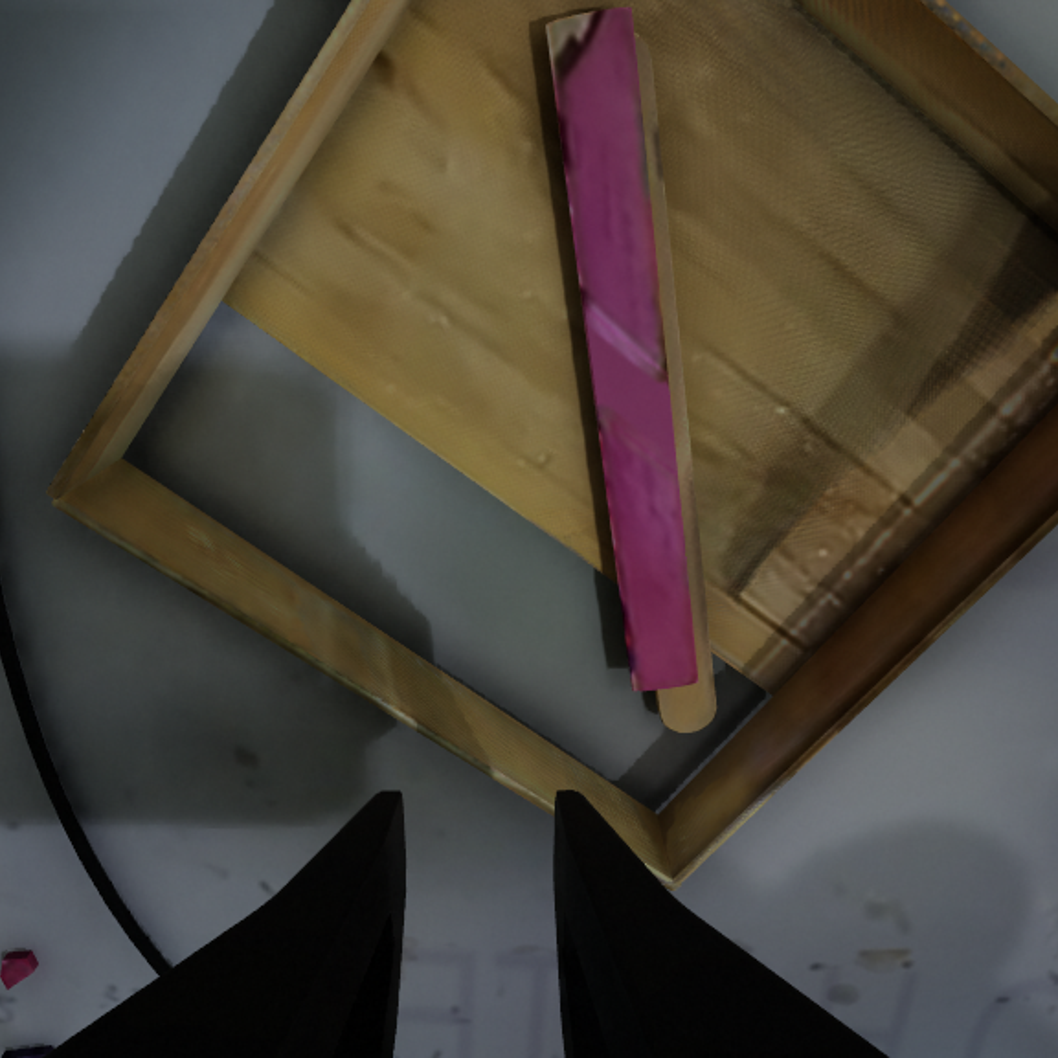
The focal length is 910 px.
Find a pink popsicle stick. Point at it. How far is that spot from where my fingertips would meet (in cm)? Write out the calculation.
Where the fingertips would meet: pixel (479, 831), depth ≈ 11.4 cm
Pink popsicle stick: pixel (599, 87), depth ≈ 11.1 cm
Forward = object depth − fingertip depth = 11.1 − 11.4 = -0.3 cm
Right of the fingertips ≈ 1.5 cm
Down from the fingertips ≈ -9.2 cm
Straight-line distance = √(forward² + right² + down²) = √((-0.3)² + 1.5² + (-9.2)²) = 9.3 cm
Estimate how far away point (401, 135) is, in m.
0.118
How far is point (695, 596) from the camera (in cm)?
13.8
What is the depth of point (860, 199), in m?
0.119
